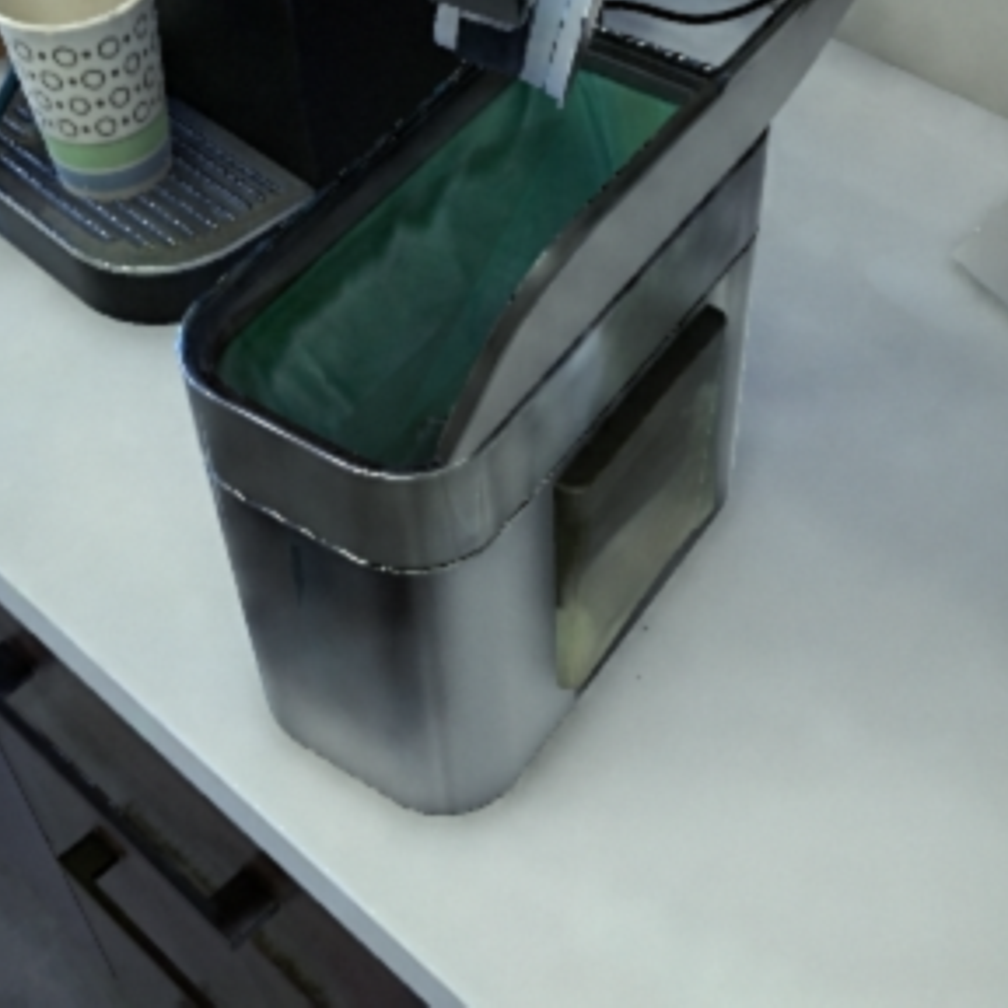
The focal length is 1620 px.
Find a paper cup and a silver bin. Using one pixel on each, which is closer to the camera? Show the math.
Paper cup: at (43, 12), depth ≈ 84.0 cm
Silver bin: at (568, 397), depth ≈ 54.4 cm
Compare the depths: 54.4 < 84.0
Closer to the camera: silver bin
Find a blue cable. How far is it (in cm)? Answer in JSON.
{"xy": [1, 103], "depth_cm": 89.0}
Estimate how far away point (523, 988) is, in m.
0.610
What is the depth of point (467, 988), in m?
0.611
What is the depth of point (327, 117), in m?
0.836
